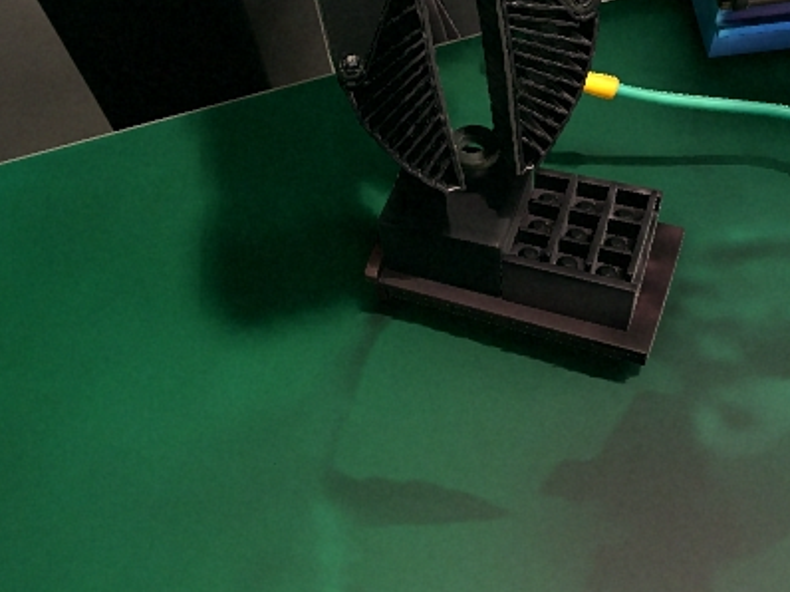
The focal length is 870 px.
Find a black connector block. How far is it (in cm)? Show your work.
Pixel: (594, 277)
Edge pixels: (383, 209), (670, 282)
Size in pixels = sqrt((670 - 383)^2 + (282 - 209)^2) = 296 px
Real size ≈ 9.5 cm
Distance = focal length * real size / size in pixels = 870 * 9.5 / 296 = 27.9 cm
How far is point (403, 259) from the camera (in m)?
0.292
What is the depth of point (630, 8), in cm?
37.0
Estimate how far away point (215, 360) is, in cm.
32.7
